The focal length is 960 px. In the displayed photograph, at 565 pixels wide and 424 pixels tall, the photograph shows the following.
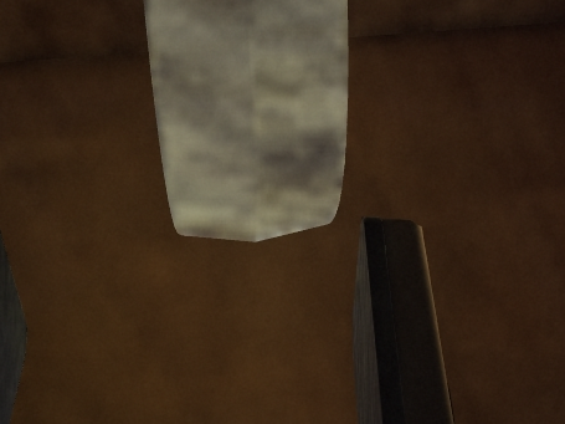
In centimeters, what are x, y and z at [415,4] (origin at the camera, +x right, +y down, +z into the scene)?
(2.9, -4.5, 21.0)

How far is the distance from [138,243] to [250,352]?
35 mm

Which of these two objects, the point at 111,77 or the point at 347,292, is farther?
the point at 111,77

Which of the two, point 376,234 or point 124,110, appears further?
point 124,110

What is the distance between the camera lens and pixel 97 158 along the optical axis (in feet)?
0.68

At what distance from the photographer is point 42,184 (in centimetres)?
20.4

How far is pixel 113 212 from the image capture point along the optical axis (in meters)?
0.20

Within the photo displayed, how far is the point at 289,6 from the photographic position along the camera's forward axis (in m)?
0.11

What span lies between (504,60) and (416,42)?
20 millimetres

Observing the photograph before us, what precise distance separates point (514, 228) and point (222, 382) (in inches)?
2.48

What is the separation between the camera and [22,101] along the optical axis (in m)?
0.22

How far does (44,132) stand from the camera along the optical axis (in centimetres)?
21.3

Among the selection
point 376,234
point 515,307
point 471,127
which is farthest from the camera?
point 471,127

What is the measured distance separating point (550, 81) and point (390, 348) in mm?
131

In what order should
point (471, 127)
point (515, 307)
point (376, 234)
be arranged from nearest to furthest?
point (376, 234)
point (515, 307)
point (471, 127)

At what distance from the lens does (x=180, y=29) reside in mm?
112

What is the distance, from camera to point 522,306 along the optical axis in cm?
17.4

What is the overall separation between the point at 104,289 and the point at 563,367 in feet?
0.29

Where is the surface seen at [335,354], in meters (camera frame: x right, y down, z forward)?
(0.010, 0.026, 0.174)

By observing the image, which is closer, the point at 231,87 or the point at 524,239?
the point at 231,87

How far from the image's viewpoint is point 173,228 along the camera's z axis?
0.19m

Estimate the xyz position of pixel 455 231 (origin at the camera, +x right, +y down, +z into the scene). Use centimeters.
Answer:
(3.3, 0.4, 18.5)

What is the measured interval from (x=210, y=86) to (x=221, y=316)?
2.95 inches
